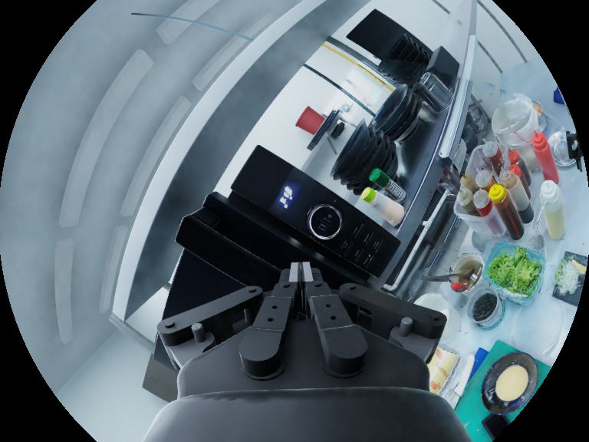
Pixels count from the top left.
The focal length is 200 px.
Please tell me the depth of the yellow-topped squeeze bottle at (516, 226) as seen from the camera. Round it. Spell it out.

Thirty-eight centimetres

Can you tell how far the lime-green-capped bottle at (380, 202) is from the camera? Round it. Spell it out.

Thirty-four centimetres

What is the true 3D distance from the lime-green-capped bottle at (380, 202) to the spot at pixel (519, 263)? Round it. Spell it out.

Fifty-one centimetres

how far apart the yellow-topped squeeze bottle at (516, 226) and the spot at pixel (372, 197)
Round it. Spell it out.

Sixty centimetres

